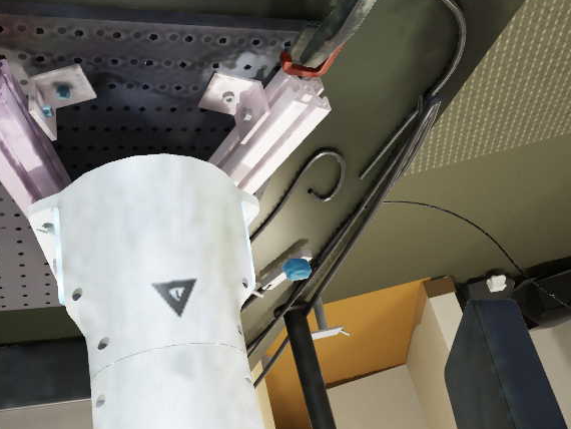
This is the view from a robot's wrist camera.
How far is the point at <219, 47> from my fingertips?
About 36.8 cm
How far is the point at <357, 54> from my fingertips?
About 43.7 cm
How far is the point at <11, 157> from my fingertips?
About 40.5 cm
